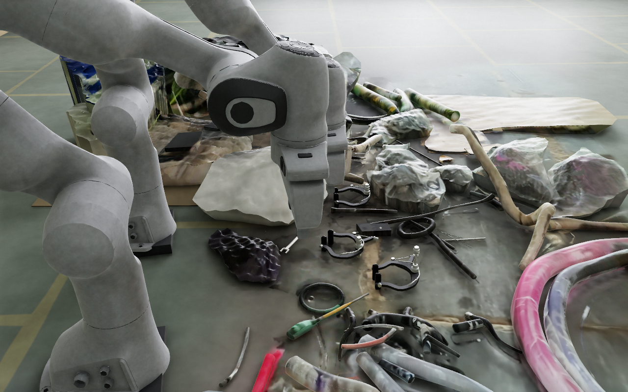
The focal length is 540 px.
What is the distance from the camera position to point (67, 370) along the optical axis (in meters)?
0.920

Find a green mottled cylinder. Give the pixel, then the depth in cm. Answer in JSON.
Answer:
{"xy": [366, 90], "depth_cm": 224.4}

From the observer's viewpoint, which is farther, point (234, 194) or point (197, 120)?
point (197, 120)

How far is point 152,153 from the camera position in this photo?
1266 millimetres

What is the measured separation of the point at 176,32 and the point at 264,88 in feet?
0.572

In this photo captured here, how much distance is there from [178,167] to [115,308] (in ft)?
2.532

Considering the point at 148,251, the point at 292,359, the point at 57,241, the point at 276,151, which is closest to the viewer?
the point at 57,241

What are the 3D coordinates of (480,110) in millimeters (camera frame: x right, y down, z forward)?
(656, -335, 2141)

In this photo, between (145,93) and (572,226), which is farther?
(572,226)

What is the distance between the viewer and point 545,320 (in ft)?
3.569

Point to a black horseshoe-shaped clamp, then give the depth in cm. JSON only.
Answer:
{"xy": [330, 237], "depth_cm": 136.1}

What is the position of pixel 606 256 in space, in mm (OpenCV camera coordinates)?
(670, 138, 1246)

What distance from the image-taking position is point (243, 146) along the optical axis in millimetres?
1689

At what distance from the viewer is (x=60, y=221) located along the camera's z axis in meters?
0.735

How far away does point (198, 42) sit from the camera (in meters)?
0.823

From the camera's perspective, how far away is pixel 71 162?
810 mm

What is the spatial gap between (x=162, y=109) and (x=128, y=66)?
28.77 inches

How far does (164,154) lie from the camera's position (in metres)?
1.666

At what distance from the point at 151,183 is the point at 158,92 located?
634 millimetres
